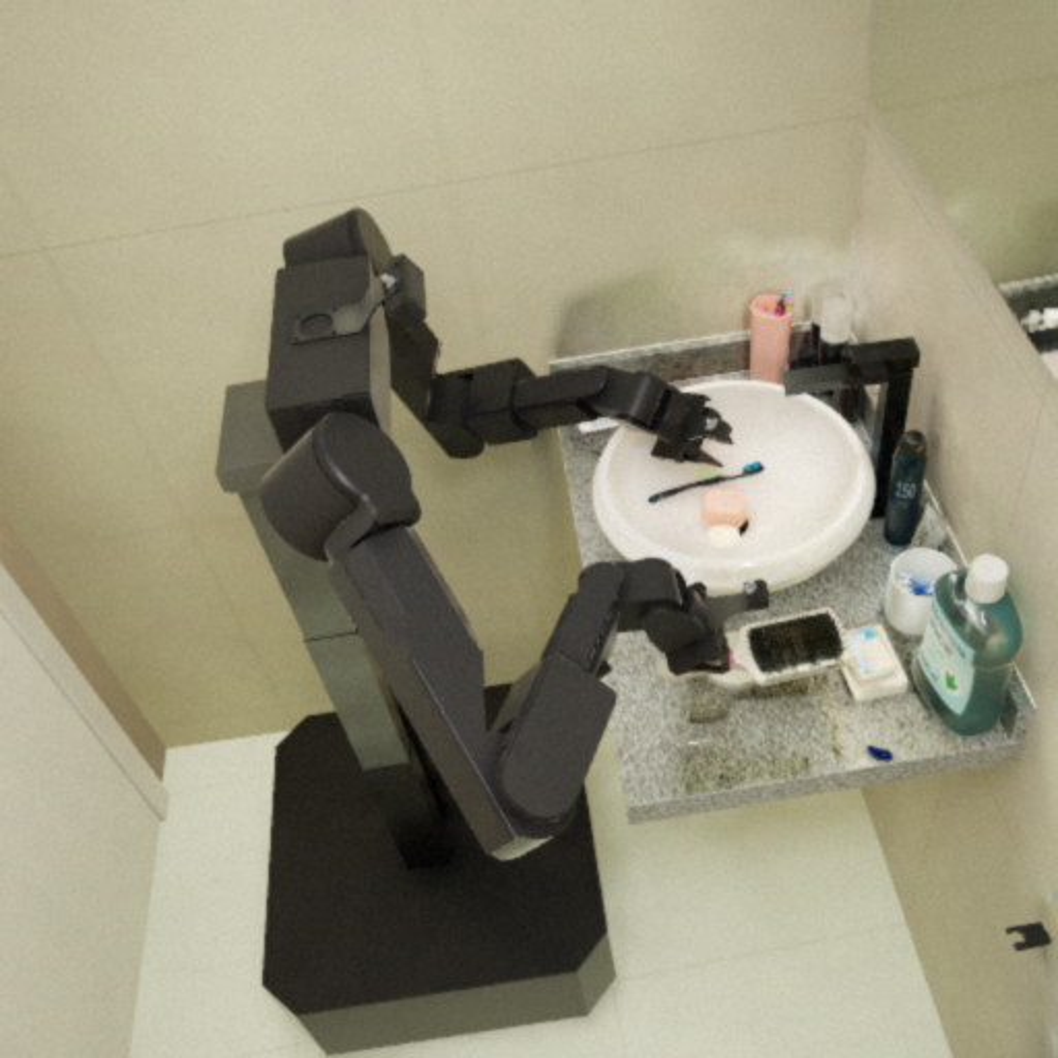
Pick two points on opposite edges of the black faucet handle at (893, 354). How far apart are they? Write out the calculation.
Real size ≈ 8.2 cm
Endpoints: (853, 359), (919, 351)
Size in the image = √((919 − 853)² + (359 − 351)²) = 66 px
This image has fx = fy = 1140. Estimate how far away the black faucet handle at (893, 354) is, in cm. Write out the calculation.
Depth = focal length × real size / size in the image = 1140 × 8.2 / 66 = 141.6 cm
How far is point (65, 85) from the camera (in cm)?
148.9
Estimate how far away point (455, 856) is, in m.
2.079
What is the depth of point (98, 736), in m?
2.239
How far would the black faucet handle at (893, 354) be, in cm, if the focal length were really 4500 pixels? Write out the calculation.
Depth = focal length × real size / size in the image = 4500 × 8.2 / 66 = 559.1 cm
